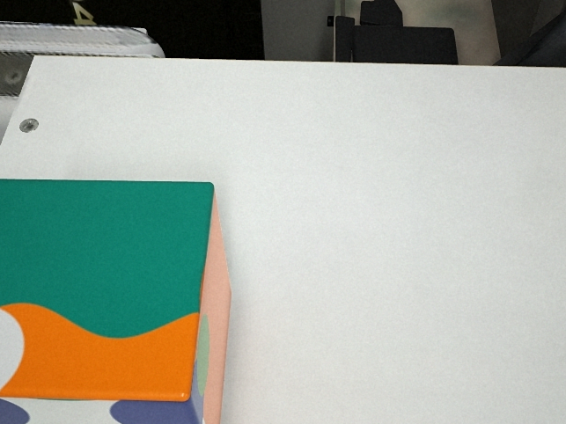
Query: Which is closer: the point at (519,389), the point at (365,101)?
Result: The point at (519,389).
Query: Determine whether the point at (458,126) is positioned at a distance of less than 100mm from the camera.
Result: No.
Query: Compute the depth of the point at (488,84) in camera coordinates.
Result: Around 282mm.
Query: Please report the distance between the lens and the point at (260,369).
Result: Around 216mm.
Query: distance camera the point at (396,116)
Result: Around 273mm.
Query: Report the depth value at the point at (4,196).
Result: Around 182mm.
